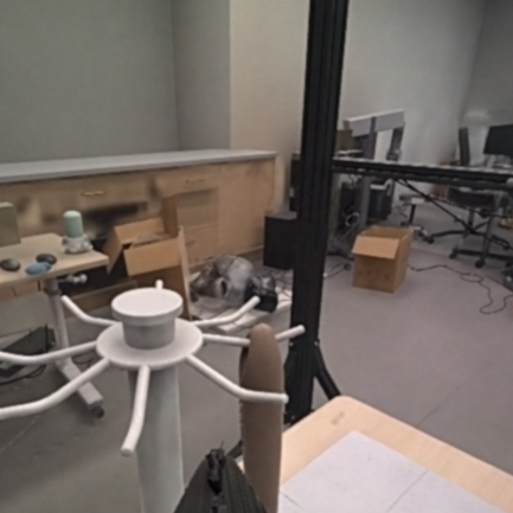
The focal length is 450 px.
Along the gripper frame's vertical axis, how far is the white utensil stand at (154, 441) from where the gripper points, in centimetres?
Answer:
Down by 4.6 cm.
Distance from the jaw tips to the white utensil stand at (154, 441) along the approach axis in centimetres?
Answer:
~6.8 cm.
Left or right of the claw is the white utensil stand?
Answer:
Left.
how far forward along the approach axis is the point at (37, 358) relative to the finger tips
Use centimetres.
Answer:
~7.1 cm.
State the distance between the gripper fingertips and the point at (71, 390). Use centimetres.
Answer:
~6.9 cm.
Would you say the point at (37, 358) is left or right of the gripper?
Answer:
Left.
